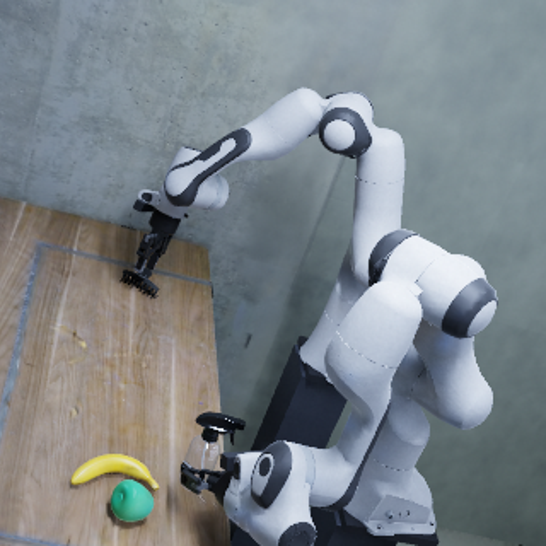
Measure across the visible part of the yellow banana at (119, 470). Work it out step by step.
Real size ≈ 14.3 cm
Opposite edges: (78, 467), (150, 473)
Apparent size = √((150 - 78)² + (473 - 467)²) = 72 px
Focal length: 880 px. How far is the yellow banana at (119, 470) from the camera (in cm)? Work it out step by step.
Depth = focal length × real size / apparent size = 880 × 14.3 / 72 = 174.8 cm
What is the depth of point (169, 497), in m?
1.698
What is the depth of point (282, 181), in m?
2.556
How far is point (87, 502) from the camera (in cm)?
162.5
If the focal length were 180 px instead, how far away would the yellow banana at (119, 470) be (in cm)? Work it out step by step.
Depth = focal length × real size / apparent size = 180 × 14.3 / 72 = 35.8 cm
